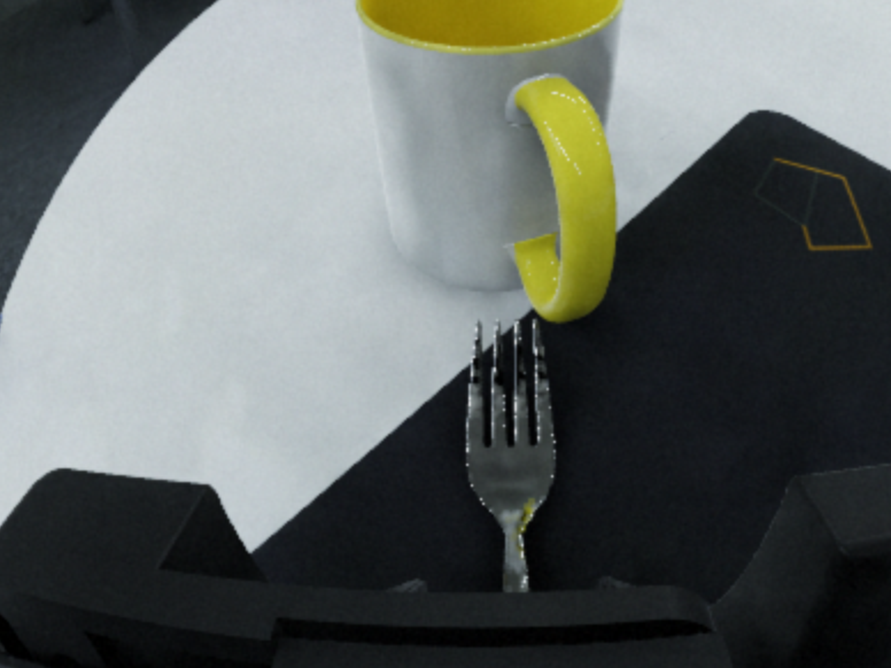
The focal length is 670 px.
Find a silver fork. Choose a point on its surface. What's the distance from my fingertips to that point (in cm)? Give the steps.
Where the fingertips would meet: at (511, 593), depth ~ 14.9 cm
Silver fork: at (504, 480), depth ~ 18.3 cm
Forward = object depth - fingertip depth = 18.3 - 14.9 = 3.4 cm
Right of the fingertips ~ -0.3 cm
Down from the fingertips ~ -1.9 cm
Straight-line distance = sqrt(forward**2 + right**2 + down**2) = sqrt(3.4**2 + (-0.3)**2 + (-1.9)**2) = 3.9 cm
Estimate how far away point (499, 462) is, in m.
0.19
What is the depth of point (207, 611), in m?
0.04
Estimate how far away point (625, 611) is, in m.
0.04
